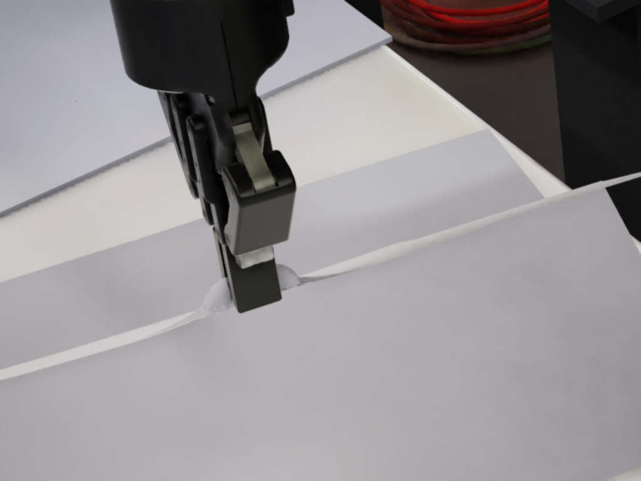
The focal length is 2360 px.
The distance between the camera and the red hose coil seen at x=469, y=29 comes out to 2.9 meters.
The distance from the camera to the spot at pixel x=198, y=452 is 1.2 meters.
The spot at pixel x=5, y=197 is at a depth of 1.5 meters.
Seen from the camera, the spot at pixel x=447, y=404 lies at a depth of 1.2 meters.
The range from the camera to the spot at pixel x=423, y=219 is 1.4 meters.
